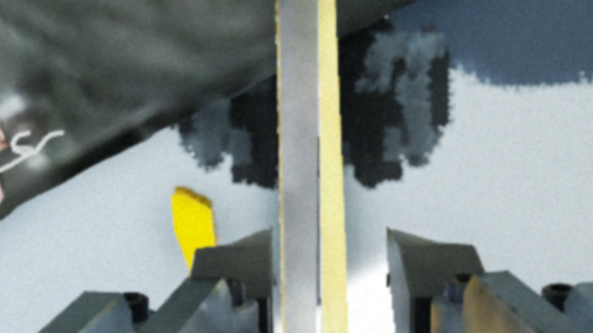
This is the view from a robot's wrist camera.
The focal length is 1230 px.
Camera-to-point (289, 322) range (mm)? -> 261 millimeters
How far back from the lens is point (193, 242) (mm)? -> 262 millimeters
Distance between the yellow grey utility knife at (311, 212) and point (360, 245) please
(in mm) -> 18 millimeters
